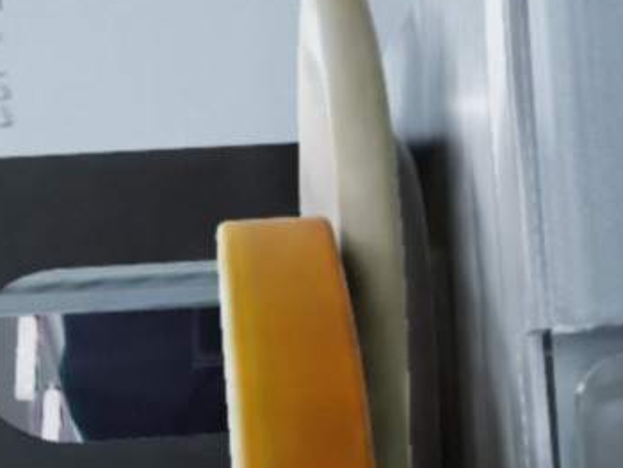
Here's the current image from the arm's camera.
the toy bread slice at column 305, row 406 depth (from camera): 0.19 meters.
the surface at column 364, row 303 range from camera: 0.23 meters.
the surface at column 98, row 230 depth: 0.35 meters.
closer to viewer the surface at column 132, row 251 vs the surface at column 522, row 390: The surface at column 522, row 390.
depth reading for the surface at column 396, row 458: 0.23 meters.
